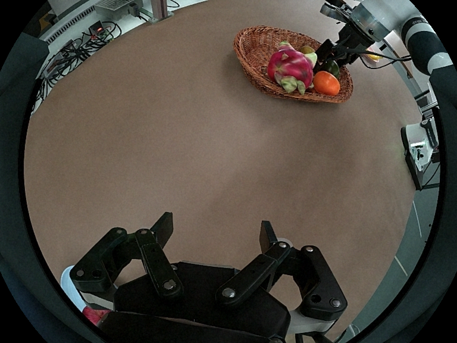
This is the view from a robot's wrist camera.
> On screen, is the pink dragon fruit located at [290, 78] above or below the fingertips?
above
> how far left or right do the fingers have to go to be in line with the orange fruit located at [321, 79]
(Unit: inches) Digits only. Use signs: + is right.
8.9
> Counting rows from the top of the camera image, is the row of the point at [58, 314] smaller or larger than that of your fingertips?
larger
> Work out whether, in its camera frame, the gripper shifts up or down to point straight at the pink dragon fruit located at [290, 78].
up
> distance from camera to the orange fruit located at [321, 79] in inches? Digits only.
12.9
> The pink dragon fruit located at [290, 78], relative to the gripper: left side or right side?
right
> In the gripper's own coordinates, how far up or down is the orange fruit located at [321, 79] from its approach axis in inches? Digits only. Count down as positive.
-9.2
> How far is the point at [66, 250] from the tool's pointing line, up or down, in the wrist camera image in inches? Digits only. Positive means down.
5.5
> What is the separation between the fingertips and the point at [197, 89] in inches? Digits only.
11.7
